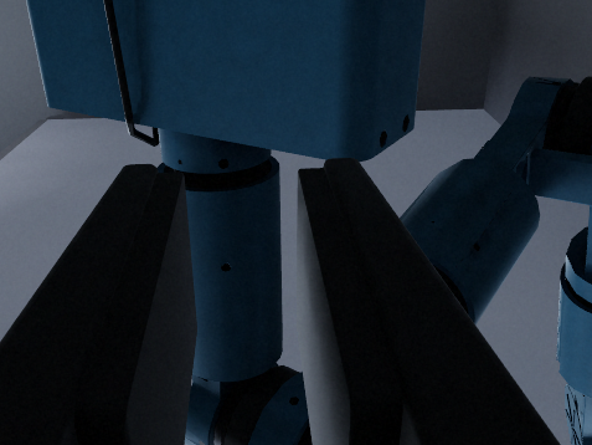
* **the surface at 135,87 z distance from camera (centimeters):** 21.2
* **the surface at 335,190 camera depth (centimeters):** 6.4
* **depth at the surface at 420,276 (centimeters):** 4.7
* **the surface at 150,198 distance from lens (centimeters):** 6.3
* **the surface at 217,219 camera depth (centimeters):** 22.1
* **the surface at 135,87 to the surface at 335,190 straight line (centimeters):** 16.6
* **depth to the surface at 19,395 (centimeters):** 3.4
